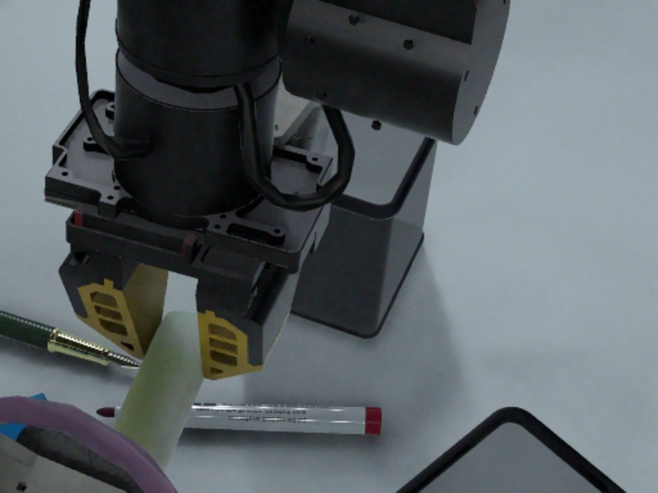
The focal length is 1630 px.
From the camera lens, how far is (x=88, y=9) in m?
0.56

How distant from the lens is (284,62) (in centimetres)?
51.4

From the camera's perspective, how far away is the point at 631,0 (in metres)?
0.97

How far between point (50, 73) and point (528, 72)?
268 mm

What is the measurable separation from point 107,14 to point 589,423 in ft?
1.22

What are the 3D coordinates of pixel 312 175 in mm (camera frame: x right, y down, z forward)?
(-6, -26, 601)

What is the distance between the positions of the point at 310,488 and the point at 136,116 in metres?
0.24

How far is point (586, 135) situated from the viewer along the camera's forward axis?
35.05 inches

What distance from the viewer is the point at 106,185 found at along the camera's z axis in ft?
1.92

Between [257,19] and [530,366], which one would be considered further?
[530,366]

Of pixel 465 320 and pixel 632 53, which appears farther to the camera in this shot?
pixel 632 53

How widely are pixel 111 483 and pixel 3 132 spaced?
438 mm

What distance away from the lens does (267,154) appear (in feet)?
1.89

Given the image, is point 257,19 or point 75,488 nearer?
point 75,488

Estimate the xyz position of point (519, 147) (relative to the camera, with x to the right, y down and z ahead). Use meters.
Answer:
(0.104, -0.054, 0.882)

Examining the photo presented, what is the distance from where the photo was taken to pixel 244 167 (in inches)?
21.68

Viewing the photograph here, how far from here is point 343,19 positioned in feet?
1.65
